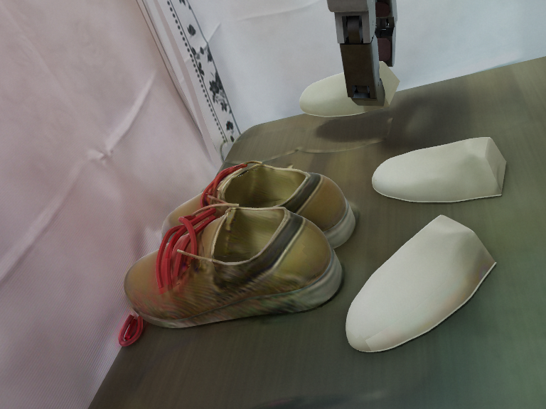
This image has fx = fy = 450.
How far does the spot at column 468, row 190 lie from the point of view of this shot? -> 47.4 cm
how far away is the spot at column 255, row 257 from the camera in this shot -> 42.0 cm
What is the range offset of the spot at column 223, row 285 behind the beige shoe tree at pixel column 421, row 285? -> 7.2 cm
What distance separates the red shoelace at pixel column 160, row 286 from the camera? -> 45.5 cm
